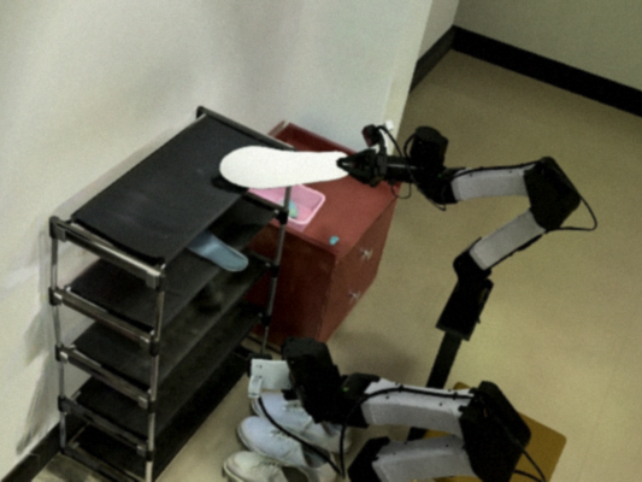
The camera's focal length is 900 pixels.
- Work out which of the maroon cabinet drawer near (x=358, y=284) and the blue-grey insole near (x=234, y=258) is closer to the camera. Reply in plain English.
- The blue-grey insole is closer.
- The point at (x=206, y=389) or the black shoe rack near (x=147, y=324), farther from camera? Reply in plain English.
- It's the point at (x=206, y=389).
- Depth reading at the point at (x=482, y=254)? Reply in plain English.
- Depth: 1.93 m.
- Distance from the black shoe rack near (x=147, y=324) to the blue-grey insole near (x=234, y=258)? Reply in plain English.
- Roughly 0.27 m.
